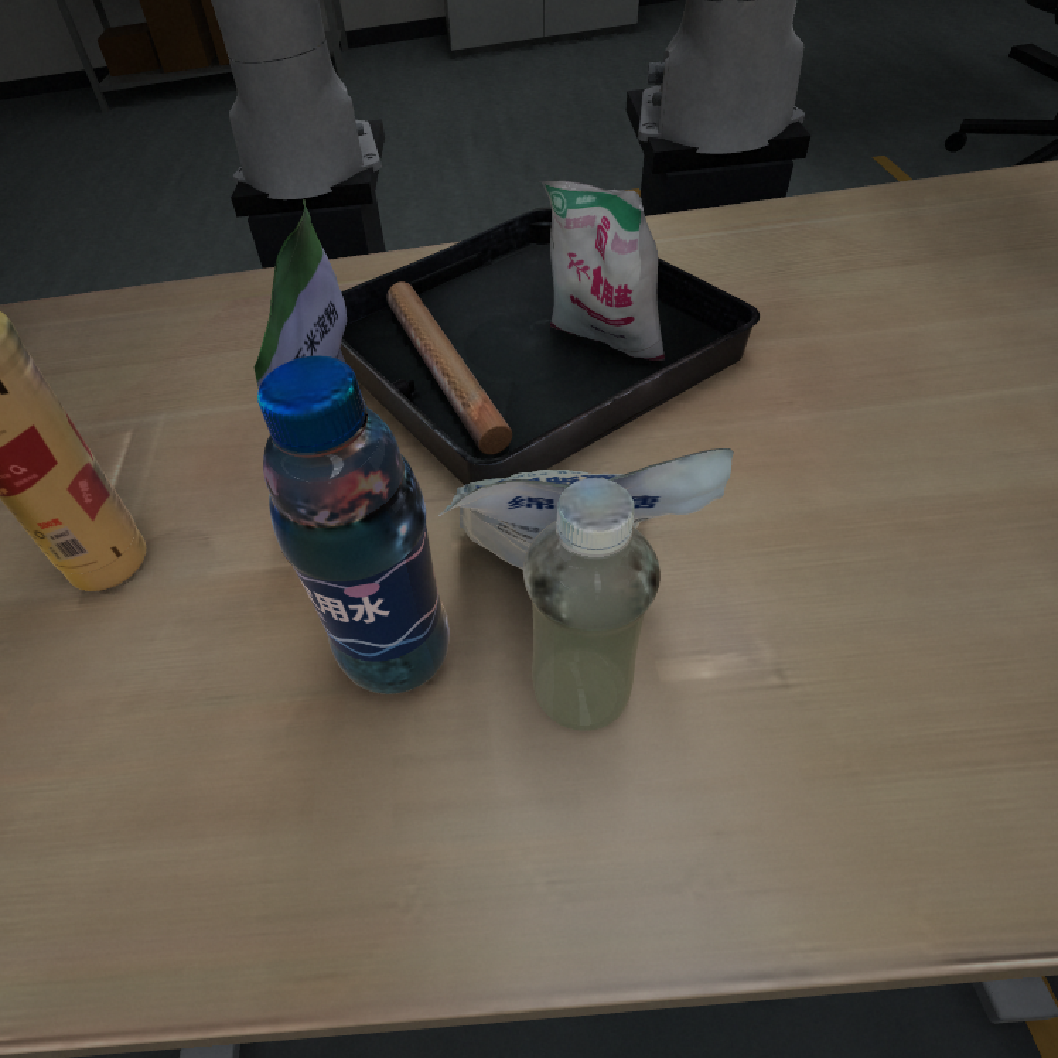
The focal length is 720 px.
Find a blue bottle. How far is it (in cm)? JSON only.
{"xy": [385, 560], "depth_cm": 32.6}
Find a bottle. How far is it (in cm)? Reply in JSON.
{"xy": [573, 648], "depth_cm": 33.0}
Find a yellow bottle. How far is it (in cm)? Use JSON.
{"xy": [54, 487], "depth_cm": 43.1}
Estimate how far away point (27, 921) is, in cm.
36.1
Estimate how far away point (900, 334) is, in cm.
59.0
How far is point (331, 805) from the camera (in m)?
0.383
